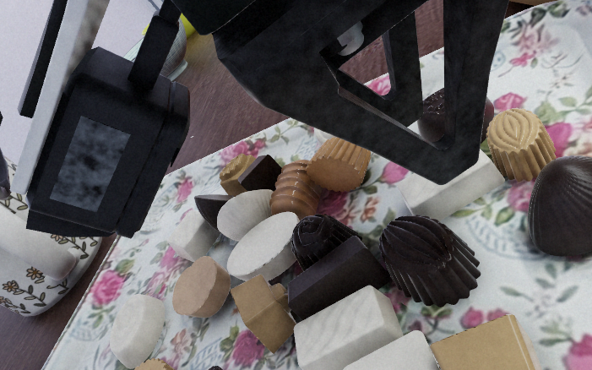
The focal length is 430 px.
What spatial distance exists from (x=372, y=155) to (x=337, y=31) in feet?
0.438

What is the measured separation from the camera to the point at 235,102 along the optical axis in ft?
1.290

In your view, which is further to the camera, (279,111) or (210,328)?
(210,328)

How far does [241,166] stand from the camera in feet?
0.834

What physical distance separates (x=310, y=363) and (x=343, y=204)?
0.263 ft

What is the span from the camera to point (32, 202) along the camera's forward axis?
0.114m

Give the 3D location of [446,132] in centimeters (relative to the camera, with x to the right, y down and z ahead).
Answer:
(4.5, -1.6, 12.9)

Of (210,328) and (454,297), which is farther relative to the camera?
(210,328)

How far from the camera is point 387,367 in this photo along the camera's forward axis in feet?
0.400

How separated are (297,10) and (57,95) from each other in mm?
59

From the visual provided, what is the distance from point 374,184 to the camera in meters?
0.198

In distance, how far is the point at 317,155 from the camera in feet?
0.662

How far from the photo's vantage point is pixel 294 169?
215 mm

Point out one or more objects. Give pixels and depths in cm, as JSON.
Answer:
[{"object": "dark shell-shaped chocolate", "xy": [562, 218], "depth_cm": 12.1}, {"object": "brown chocolate", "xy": [268, 309], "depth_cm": 15.8}]

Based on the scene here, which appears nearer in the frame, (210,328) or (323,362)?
(323,362)

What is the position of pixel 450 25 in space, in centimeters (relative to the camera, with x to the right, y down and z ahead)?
(3.9, -4.0, 10.7)

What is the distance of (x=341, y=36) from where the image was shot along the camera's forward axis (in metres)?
0.087

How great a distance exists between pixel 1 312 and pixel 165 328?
0.869 ft
